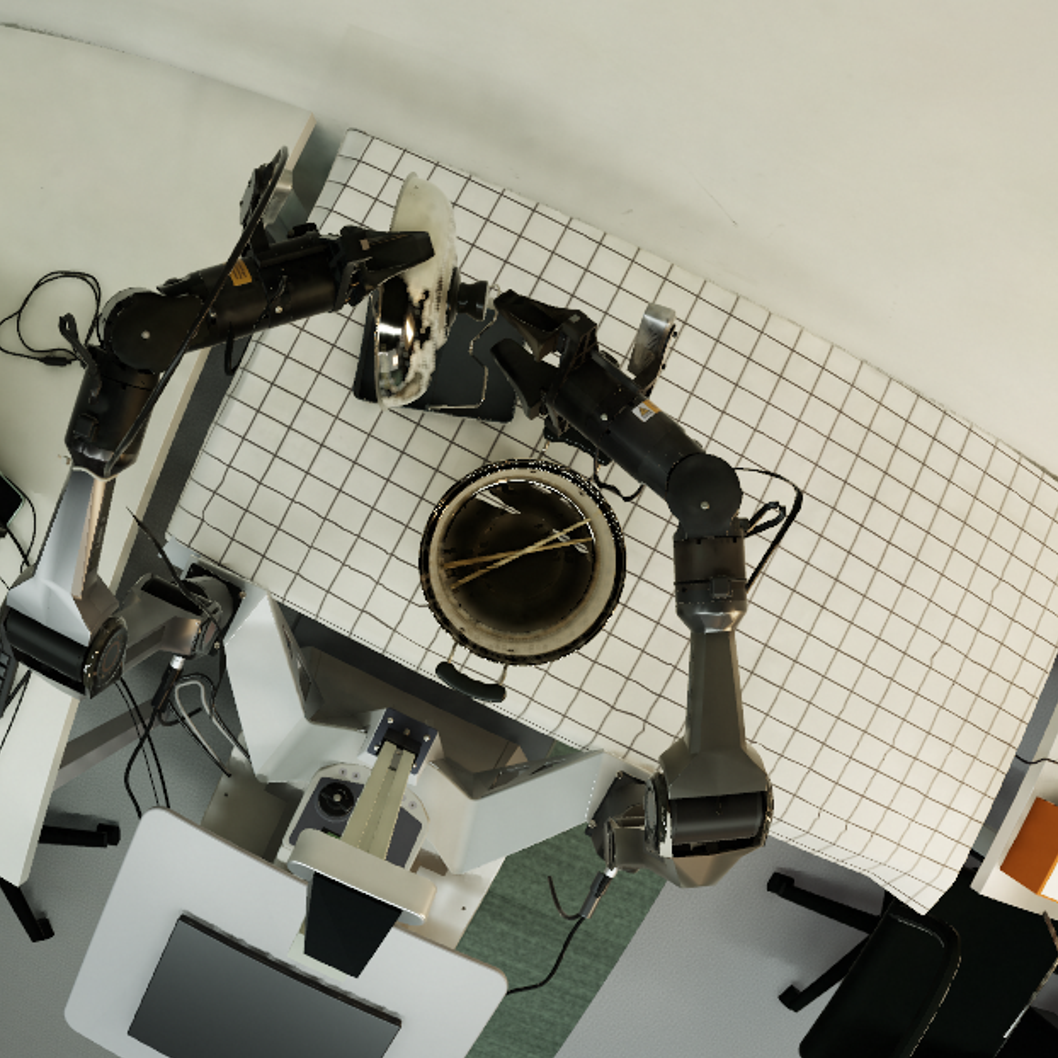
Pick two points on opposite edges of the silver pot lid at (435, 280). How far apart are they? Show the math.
Actual size ≈ 17.4 cm
Opposite edges: (421, 396), (446, 195)
Apparent size = √((446 - 421)² + (396 - 195)²) = 203 px
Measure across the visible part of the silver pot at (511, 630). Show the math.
Actual size ≈ 22.7 cm
Opposite edges: (436, 620), (608, 504)
Apparent size = √((608 - 436)² + (620 - 504)²) = 207 px
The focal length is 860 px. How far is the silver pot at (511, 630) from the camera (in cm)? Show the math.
Distance = focal length × actual size / apparent size = 860 × 22.7 / 207 = 94.3 cm
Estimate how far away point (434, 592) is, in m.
0.93
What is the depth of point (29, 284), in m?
1.08
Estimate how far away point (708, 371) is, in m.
1.05
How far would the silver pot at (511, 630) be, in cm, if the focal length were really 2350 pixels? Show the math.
Distance = focal length × actual size / apparent size = 2350 × 22.7 / 207 = 257.7 cm
